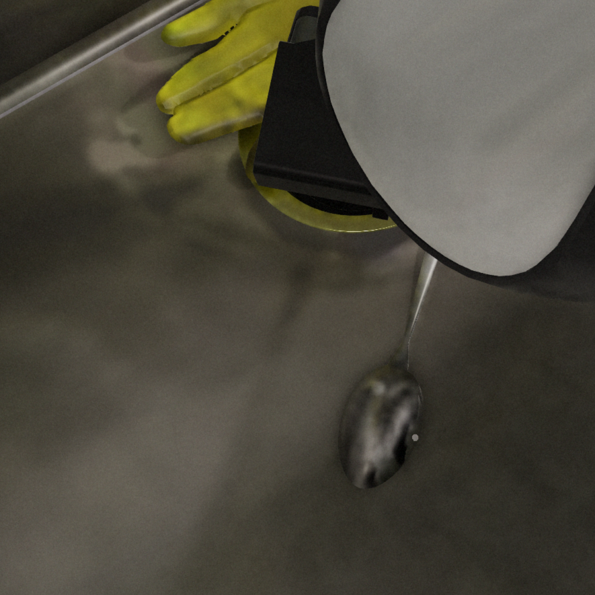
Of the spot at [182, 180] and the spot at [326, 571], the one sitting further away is the spot at [182, 180].
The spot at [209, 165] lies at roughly 67.0 centimeters from the camera.
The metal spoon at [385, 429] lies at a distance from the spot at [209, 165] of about 16.5 centimeters.
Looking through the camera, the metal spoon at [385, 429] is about 59.2 centimeters away.
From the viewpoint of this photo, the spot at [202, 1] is 70.7 centimeters away.
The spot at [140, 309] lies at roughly 63.5 centimeters from the camera.
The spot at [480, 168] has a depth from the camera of 23.9 centimeters.
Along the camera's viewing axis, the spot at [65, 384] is 61.9 centimeters out.
